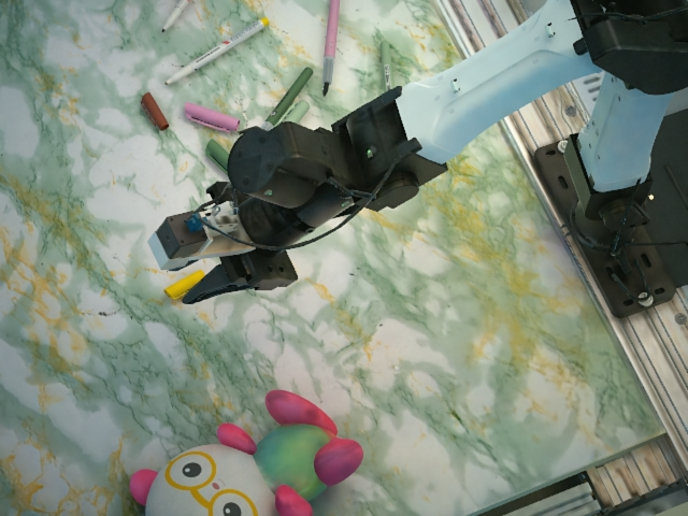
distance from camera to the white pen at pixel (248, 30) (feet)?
6.6
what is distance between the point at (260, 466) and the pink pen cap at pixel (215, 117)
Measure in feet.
1.3
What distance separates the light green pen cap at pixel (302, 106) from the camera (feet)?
6.4
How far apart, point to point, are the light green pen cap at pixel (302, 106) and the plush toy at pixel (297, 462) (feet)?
1.3
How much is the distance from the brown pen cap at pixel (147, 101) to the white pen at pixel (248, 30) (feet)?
0.4
